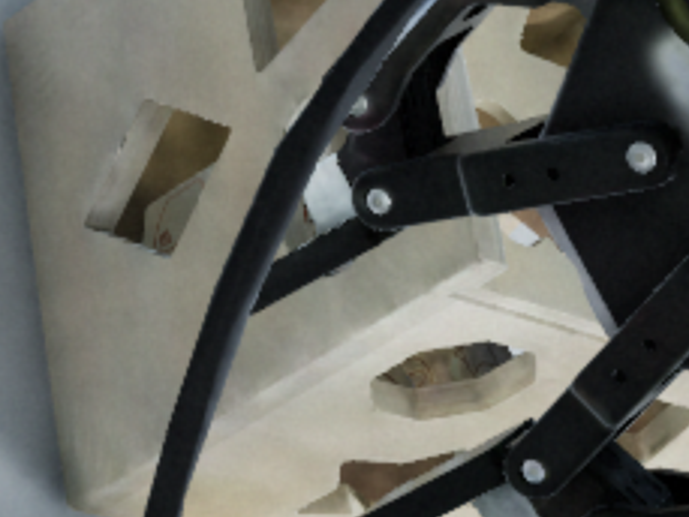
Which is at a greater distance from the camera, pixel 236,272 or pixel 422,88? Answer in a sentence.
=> It would be pixel 422,88.
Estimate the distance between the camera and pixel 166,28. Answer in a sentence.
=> Its depth is about 863 millimetres.
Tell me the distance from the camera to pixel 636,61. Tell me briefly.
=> Looks like 629 millimetres.
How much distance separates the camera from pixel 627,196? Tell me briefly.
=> About 637 millimetres.
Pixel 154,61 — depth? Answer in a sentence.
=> That's 864 millimetres.
